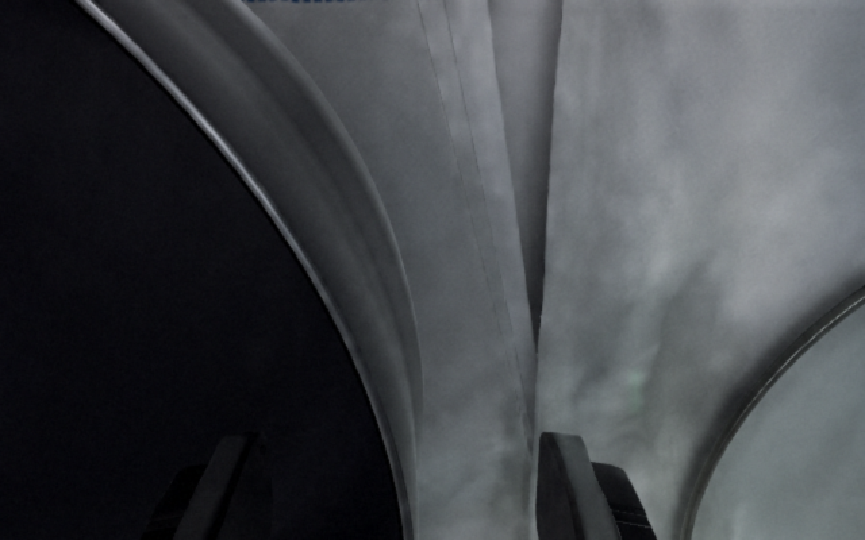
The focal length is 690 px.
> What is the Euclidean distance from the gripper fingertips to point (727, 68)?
The fingertips are 0.133 m from point (727, 68).
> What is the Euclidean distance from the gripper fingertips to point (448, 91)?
The fingertips are 0.103 m from point (448, 91).
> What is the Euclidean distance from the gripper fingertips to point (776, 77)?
The fingertips are 0.141 m from point (776, 77).
